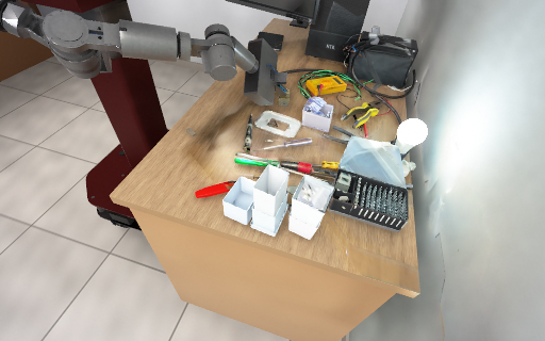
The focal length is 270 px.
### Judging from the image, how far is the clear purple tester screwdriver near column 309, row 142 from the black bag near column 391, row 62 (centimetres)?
49.8 centimeters.

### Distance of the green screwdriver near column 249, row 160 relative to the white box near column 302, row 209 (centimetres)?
21.6 centimeters.

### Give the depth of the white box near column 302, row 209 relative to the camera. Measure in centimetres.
50.0 centimeters.

